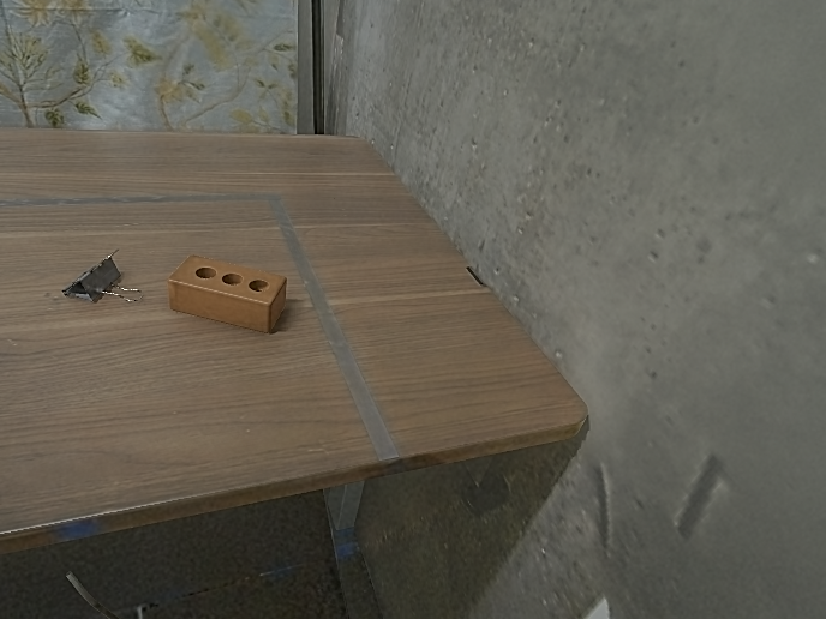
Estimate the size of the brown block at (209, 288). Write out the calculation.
Physical size ≈ 12.0 cm
Endpoints: (168, 278), (284, 307)
Size in pixels = √((284 - 168)² + (307 - 278)²) = 120 px
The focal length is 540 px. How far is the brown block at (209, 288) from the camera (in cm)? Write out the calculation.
Distance = focal length · physical size / size in pixels = 540 · 12.0 / 120 = 54.0 cm
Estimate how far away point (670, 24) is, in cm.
42.5
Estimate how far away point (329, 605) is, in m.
1.197
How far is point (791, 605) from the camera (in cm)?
37.2
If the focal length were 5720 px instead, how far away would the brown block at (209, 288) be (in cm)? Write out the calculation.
Distance = focal length · physical size / size in pixels = 5720 · 12.0 / 120 = 572.0 cm
